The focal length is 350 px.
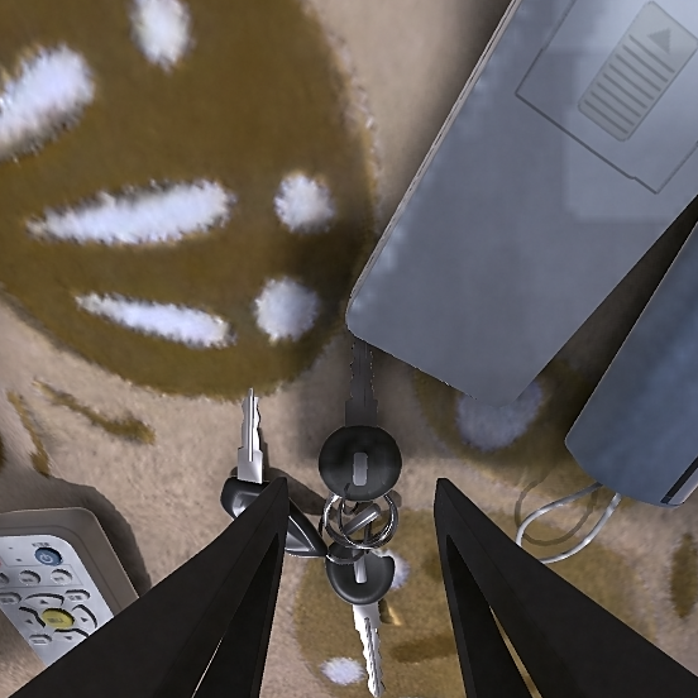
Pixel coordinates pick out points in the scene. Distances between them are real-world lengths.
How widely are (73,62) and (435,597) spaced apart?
210mm

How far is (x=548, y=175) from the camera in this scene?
0.222ft

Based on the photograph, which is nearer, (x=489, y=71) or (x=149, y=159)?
(x=489, y=71)

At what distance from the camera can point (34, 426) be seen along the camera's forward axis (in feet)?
0.394

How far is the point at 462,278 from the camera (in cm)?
7.6

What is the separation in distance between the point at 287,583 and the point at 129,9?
0.622 ft

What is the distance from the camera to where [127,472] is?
126 mm

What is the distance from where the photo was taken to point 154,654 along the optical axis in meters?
0.044

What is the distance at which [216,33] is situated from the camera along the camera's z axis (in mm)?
79

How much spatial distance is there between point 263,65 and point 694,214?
11.3 centimetres

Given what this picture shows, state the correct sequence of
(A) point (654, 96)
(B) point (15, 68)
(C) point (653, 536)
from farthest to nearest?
(C) point (653, 536), (B) point (15, 68), (A) point (654, 96)

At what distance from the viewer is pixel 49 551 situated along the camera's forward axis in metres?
0.115

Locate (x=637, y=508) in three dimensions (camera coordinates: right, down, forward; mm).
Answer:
(101, 56, 119)

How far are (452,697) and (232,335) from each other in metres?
0.211

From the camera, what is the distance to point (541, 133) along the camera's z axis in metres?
0.065

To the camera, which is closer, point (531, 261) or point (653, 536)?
point (531, 261)

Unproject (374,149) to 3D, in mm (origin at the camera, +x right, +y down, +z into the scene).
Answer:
(7, -50, 88)
